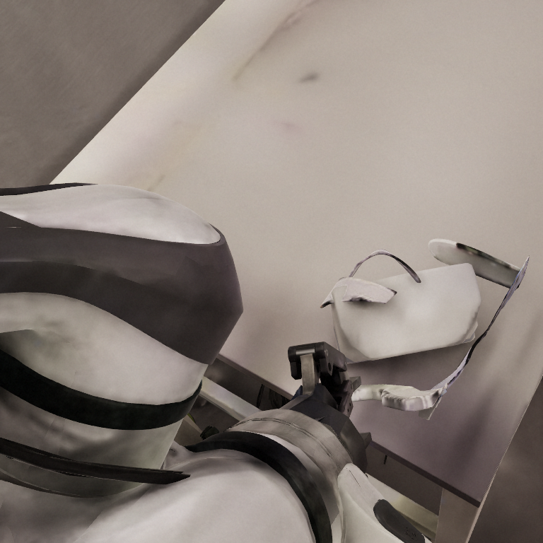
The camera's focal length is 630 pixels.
Q1. Distance from the surface at (x=280, y=208) to the white vr headset at (x=391, y=316)?
[A] 13.0cm
[B] 61.3cm
[C] 28.2cm
A1. C

Q2. Determine whether the surface at (x=280, y=208) is located at a distance greater than 49cm from the camera.
[A] Yes
[B] No
A2. A

Q3. What's the spatial distance between the surface at (x=121, y=21) and the surface at (x=414, y=463)?
[A] 69.3cm
[B] 117.0cm
[C] 197.6cm
A3. B

Q4. Tell me the distance from the camera to the surface at (x=414, y=463).
[A] 149.1cm
[B] 66.3cm
[C] 99.4cm
[D] 44.2cm
A4. B

Q5. What's the camera's distance to the white vr headset at (x=391, y=316)?
[A] 114.7cm
[B] 198.6cm
[C] 66.2cm
A5. C

Q6. Which one is farther, camera-wise: the surface at (x=121, y=21) or the surface at (x=388, y=248)?
[A] the surface at (x=121, y=21)
[B] the surface at (x=388, y=248)
A6. A

